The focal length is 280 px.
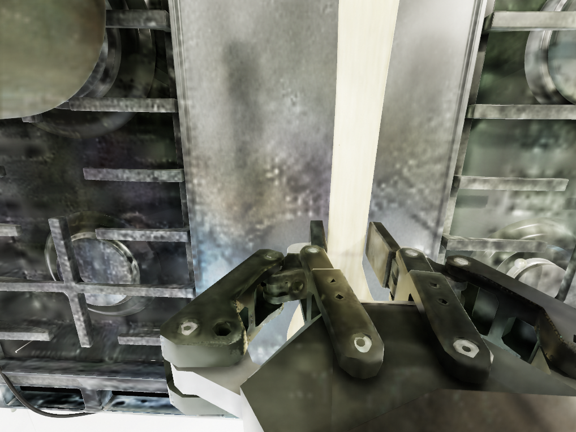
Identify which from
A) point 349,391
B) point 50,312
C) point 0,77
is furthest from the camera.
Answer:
point 50,312

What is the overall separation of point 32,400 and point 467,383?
0.488m

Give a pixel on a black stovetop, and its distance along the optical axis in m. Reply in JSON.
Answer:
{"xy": [137, 104], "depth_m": 0.227}

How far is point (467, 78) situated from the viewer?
21.4 centimetres

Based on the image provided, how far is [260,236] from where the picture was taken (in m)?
0.264

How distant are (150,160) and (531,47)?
14.45 inches

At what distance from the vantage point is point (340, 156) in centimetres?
14.6

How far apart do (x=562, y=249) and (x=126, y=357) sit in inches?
19.75

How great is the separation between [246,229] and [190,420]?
0.304 meters

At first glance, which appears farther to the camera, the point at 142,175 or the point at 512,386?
the point at 142,175

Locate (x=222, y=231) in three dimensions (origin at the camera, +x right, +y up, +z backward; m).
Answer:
(-0.062, -0.014, -0.264)

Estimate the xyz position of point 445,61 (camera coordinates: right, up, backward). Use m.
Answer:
(0.120, 0.117, -0.214)

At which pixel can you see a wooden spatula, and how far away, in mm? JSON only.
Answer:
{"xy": [368, 60], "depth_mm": 129}

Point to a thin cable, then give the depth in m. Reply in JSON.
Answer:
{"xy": [8, 383], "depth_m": 0.322}

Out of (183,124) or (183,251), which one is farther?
(183,251)

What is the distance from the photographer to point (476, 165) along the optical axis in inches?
11.07

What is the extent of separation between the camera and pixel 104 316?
1.166 feet

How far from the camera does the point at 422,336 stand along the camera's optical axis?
0.268 feet

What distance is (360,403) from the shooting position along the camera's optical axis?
0.063 m

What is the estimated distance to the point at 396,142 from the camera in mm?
233
